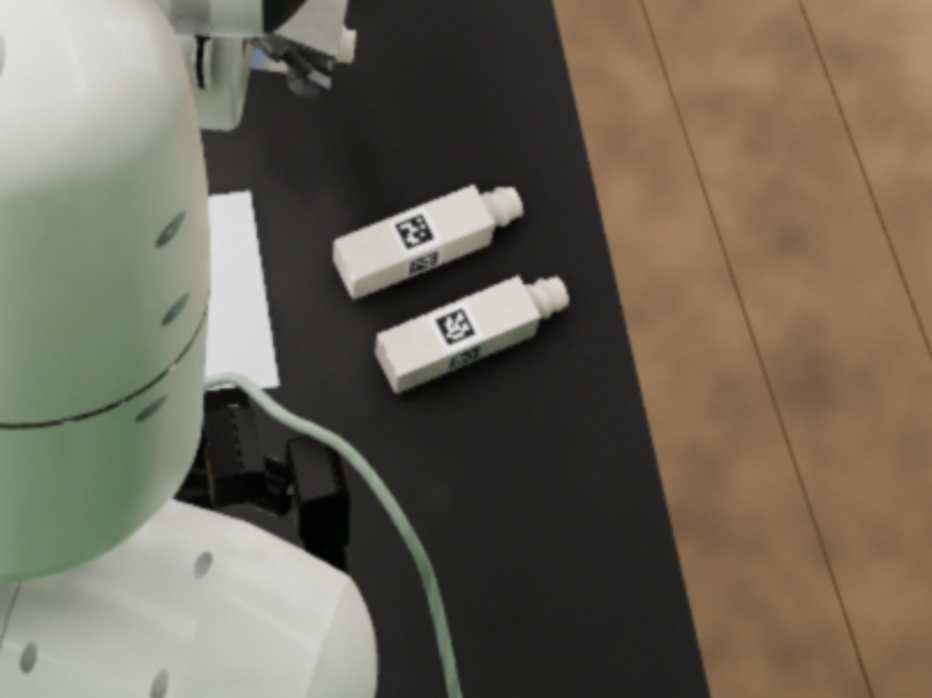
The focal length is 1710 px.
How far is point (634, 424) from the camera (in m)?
1.087
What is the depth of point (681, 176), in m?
1.987
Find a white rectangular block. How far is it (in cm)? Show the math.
Position in the image: (484, 315)
Opposite edges: (381, 366), (564, 288)
Apparent span = √((564 - 381)² + (366 - 288)²) = 199 px
Physical span ≈ 12.8 cm
Depth = focal length · physical span / apparent span = 1710 · 12.8 / 199 = 110.0 cm
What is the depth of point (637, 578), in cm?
104.9
